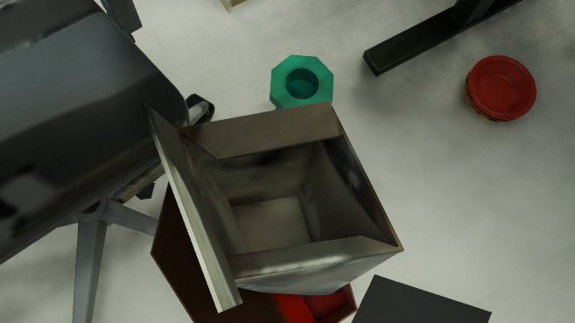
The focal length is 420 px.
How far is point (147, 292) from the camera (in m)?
0.937
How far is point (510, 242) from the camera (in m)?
1.017
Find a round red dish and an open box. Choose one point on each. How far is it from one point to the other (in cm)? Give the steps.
Round red dish: at (496, 79), depth ≈ 109.3 cm
Open box: at (286, 185), depth ≈ 75.7 cm
Gap across the image ≈ 60.2 cm
Depth gap = 109.3 − 75.7 = 33.6 cm
Straight-line distance = √(gap across the image² + depth gap²) = √(60.2² + 33.6²) = 68.9 cm
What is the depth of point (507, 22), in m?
1.151
